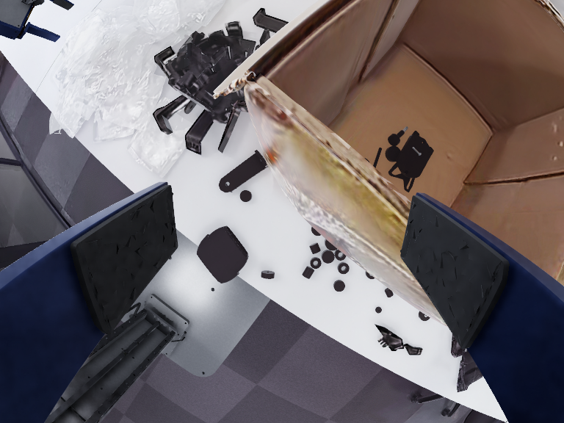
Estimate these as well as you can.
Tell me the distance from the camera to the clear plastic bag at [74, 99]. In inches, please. 16.2 in
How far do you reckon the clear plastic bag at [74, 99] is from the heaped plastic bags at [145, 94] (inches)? 7.6 in
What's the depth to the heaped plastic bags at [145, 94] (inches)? 16.8 in
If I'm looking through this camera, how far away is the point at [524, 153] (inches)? 10.8 in
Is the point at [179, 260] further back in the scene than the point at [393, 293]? Yes
